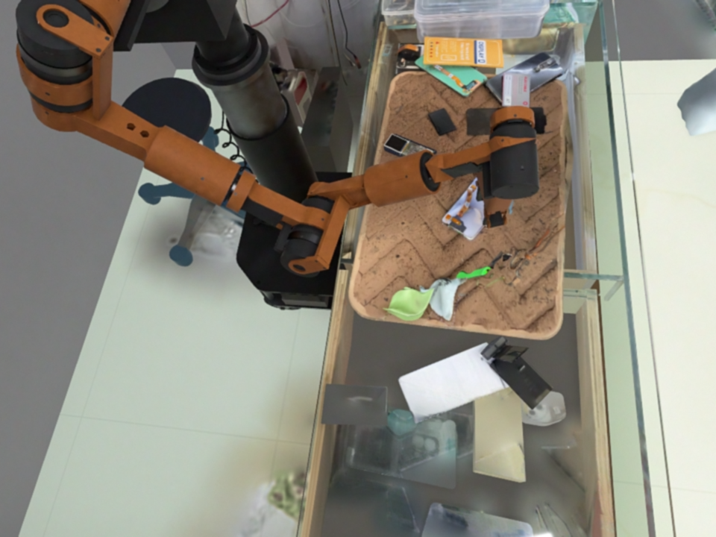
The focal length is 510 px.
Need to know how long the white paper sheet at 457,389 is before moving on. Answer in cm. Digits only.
16.3
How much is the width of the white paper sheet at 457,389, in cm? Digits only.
8.6
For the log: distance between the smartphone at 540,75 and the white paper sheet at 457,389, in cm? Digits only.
73.3
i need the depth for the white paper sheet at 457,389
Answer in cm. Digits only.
91.9
